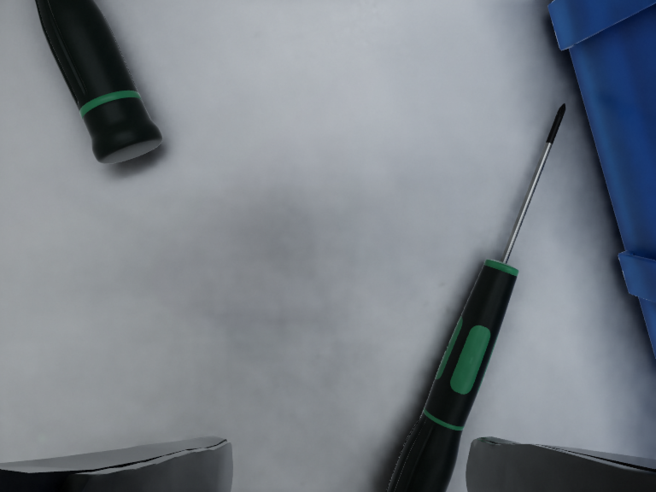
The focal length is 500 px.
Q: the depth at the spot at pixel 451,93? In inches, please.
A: The depth is 5.8 inches.
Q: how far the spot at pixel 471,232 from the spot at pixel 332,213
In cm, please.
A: Just about 4.3 centimetres.
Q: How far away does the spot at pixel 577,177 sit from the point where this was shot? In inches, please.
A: Around 6.0 inches.
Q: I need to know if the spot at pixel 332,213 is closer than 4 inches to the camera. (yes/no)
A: no
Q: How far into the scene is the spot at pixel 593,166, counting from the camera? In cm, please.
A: Looks like 15.3 centimetres.
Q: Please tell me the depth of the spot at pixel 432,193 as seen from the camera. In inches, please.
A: Somewhere near 6.0 inches.
